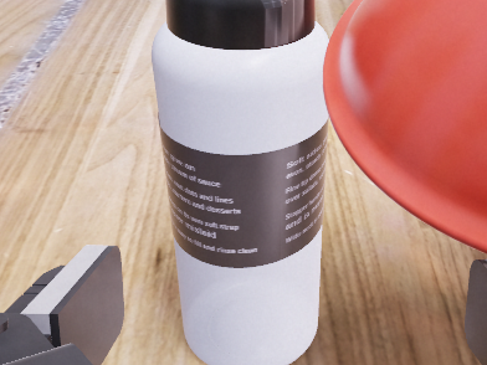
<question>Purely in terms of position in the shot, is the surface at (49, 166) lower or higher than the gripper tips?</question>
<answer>Higher</answer>
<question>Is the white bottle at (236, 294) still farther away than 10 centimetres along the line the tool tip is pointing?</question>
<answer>No</answer>
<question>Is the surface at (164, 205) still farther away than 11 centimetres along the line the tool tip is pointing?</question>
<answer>Yes</answer>
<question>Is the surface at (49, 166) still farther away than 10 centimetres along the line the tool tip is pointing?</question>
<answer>Yes</answer>
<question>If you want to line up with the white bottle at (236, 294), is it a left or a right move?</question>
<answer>Left!</answer>
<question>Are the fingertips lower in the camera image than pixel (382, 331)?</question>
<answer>No</answer>
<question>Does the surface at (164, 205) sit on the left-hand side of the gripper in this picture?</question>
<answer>Yes</answer>
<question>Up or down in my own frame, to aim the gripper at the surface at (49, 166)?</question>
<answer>Down</answer>
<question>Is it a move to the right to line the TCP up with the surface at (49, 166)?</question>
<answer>No</answer>
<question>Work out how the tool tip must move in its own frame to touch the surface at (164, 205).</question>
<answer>8.2 centimetres left / 4.6 centimetres down / 20.6 centimetres forward</answer>
